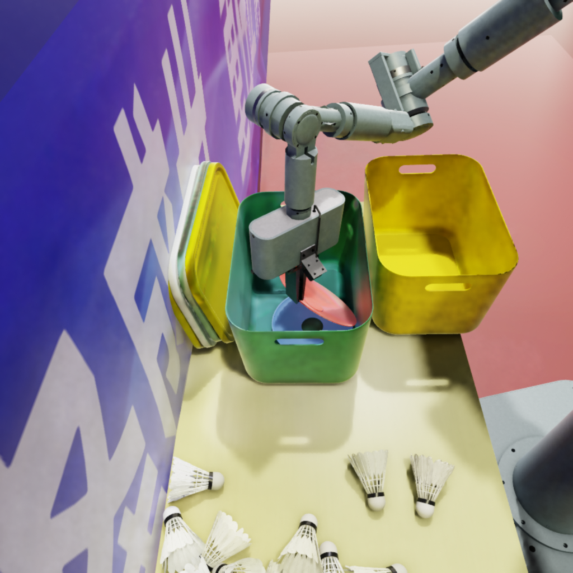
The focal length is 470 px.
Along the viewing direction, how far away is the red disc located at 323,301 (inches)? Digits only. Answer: 36.4
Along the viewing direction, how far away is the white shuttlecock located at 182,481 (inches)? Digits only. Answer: 28.0
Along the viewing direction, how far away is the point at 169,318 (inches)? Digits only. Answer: 30.0
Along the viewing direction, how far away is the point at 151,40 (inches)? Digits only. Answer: 25.0
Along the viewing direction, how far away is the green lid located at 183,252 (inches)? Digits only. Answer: 30.1
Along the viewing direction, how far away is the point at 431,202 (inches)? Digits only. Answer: 40.8
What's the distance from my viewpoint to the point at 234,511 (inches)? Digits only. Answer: 28.6
